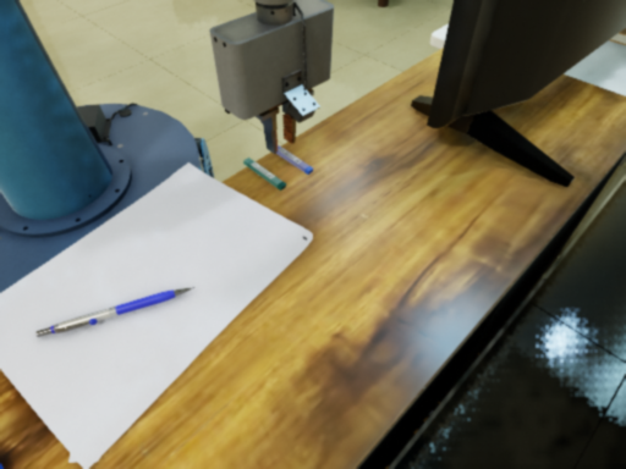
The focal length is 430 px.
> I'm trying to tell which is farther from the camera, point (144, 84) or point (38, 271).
point (144, 84)
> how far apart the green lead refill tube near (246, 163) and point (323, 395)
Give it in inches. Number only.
12.6
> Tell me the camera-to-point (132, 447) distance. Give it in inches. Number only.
13.5
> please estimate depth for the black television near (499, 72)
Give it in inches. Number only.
19.8
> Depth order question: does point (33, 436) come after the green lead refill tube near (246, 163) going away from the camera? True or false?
False.
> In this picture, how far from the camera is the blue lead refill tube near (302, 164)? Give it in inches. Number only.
22.0
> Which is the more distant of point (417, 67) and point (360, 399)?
point (417, 67)
